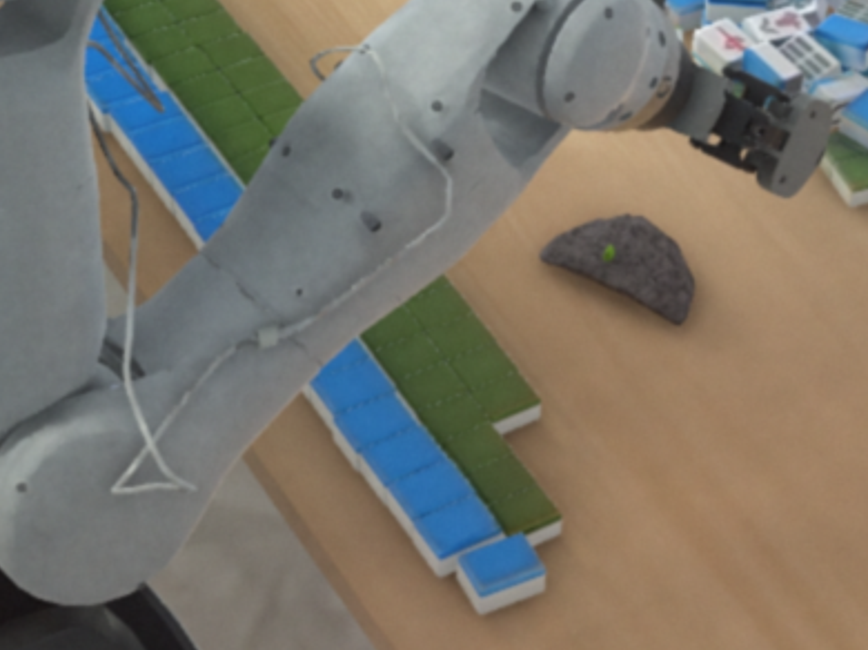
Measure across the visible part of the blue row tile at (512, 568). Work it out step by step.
Real span ≈ 4.7 cm
Edge pixels: (463, 587), (540, 558)
Span in the image = √((540 - 463)² + (587 - 558)²) = 82 px
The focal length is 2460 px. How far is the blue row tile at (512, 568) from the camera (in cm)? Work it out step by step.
Depth = focal length · real span / span in the image = 2460 · 4.7 / 82 = 141.0 cm
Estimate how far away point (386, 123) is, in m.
1.155
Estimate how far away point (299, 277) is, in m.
1.155
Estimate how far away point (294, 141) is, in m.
1.167
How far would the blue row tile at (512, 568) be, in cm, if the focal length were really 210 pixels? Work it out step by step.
Depth = focal length · real span / span in the image = 210 · 4.7 / 82 = 12.0 cm
